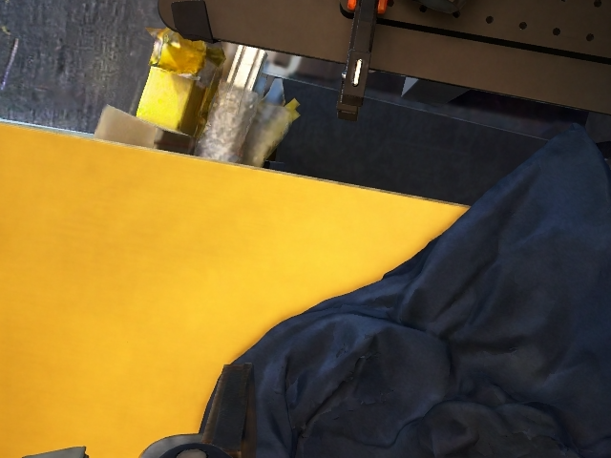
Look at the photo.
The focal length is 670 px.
(1) Point (600, 342): left or right of the hand?
Solution: right
(2) Point (582, 405): left or right of the hand?
Solution: right
(3) Point (437, 321): left or right of the hand?
Solution: right
(4) Estimate the camera's range to point (582, 405). I need it in cm. No need to be exact. Don't use digits.
Solution: fifty-three centimetres
